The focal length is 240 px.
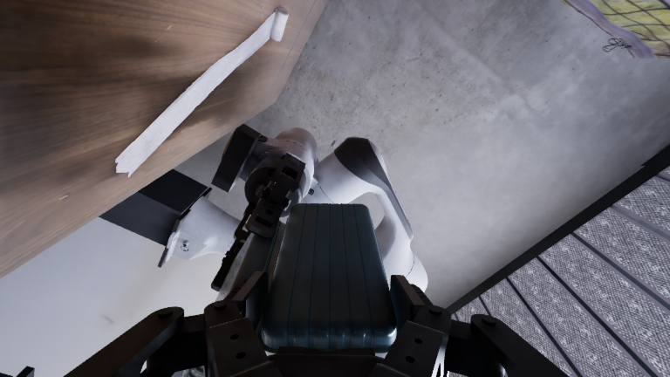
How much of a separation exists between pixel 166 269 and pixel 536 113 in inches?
68.28

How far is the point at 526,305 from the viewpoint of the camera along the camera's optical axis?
1.258 m

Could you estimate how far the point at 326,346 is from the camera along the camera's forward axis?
0.119m

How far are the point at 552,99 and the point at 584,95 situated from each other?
125 mm

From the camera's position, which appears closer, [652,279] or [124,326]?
[124,326]

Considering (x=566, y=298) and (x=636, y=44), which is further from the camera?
(x=566, y=298)

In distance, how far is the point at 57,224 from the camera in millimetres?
226

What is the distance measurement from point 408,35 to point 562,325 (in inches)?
56.23

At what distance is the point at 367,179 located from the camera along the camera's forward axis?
0.405 m

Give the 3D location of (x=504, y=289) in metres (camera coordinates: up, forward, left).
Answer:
(-0.578, 1.386, -0.973)

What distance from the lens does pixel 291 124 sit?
3.535 feet

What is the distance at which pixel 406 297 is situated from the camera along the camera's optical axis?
0.113 metres

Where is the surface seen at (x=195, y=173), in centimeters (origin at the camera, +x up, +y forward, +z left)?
(7.6, 120.1, 69.2)

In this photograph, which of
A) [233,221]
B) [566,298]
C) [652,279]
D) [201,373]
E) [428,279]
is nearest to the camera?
[201,373]

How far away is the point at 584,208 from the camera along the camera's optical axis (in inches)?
49.08

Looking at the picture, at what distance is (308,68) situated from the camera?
3.181 ft

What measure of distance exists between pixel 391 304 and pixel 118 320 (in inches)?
44.30
